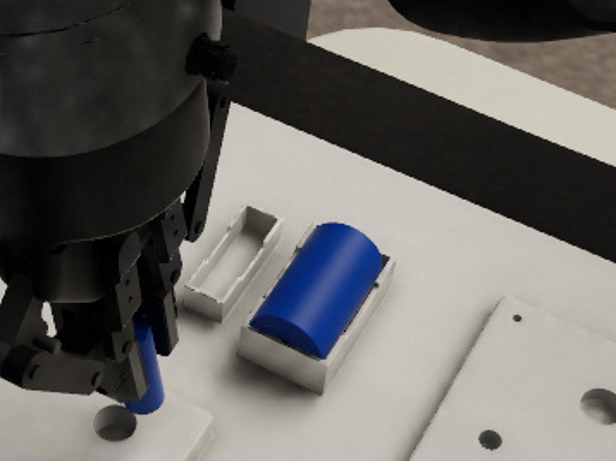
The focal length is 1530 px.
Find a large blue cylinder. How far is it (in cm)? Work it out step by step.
Position in the image: (301, 307)
Edge pixels: (287, 267), (355, 311)
Span in pixels = sqrt((355 - 287)^2 + (311 - 267)^2) = 81 px
Real span ≈ 3.3 cm
Distance from the camera = focal length * real span / span in pixels = 1530 * 3.3 / 81 = 62.3 cm
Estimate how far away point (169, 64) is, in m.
0.38
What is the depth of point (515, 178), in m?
0.70
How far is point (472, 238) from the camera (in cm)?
67.0
